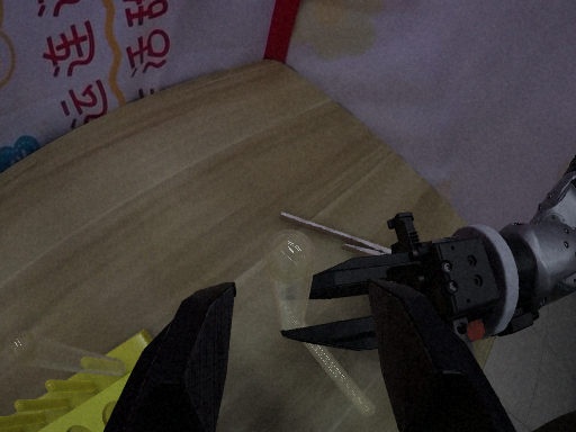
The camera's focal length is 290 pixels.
Farther one, the clear test tube near (295, 268) or the wooden test tube holder near (362, 249)?
Answer:
The wooden test tube holder
Farther one, the spot at pixel (461, 255) or the spot at pixel (160, 235)?
Answer:
The spot at pixel (160, 235)
Farther one, the spot at pixel (347, 429) or the spot at pixel (449, 254)?
Answer:
The spot at pixel (347, 429)
Farther one, the spot at pixel (264, 83) or the spot at pixel (212, 275)?
Answer:
The spot at pixel (264, 83)
